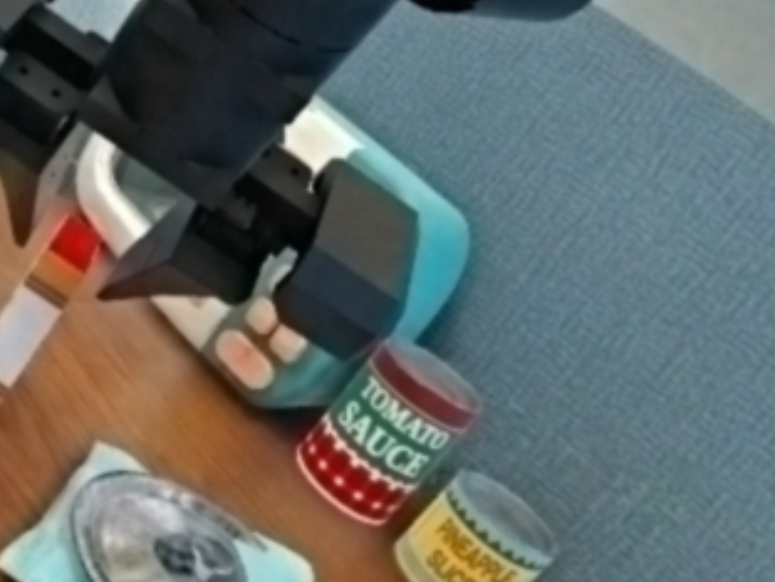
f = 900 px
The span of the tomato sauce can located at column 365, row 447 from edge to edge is 6 centimetres.
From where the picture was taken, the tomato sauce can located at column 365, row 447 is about 44 centimetres away.
